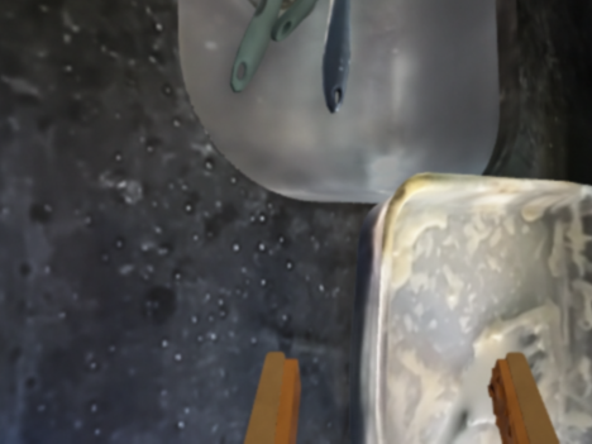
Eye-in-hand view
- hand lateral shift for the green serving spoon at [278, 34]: left by 7.1 cm
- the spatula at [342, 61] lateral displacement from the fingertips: left by 1.9 cm
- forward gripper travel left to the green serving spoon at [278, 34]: 33.9 cm
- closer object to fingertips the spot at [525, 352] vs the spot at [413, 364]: the spot at [413, 364]
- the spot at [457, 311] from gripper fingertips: 22.5 cm
